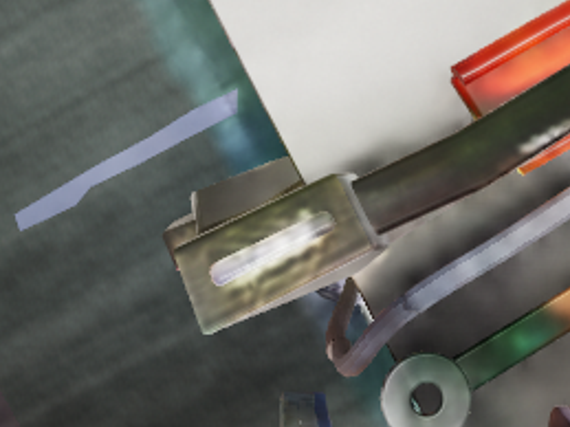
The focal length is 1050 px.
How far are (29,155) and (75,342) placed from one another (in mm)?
196

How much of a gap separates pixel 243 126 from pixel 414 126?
0.84 meters

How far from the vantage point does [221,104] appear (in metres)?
1.06

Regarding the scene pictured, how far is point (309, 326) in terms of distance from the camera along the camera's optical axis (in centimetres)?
107.4

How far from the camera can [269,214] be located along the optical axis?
0.18 meters

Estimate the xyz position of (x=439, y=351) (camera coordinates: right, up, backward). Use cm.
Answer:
(3.2, -2.9, -22.5)

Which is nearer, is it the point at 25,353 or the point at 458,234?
the point at 458,234

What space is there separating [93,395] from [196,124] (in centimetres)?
29.5

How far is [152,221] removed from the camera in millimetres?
1063

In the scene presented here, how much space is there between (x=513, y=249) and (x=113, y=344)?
2.978ft

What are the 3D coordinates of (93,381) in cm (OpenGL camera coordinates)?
(-19.5, -17.2, -107.1)

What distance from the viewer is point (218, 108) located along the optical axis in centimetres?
105.7

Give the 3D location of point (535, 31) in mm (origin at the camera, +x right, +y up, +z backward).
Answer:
(48, 35, -202)

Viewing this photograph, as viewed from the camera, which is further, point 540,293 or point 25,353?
point 25,353

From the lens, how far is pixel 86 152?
1056 millimetres

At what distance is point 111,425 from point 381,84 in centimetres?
90.9

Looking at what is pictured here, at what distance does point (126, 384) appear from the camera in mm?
1072

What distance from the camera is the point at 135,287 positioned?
1.07 meters

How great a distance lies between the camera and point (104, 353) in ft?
3.51

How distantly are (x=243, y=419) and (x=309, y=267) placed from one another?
927 mm
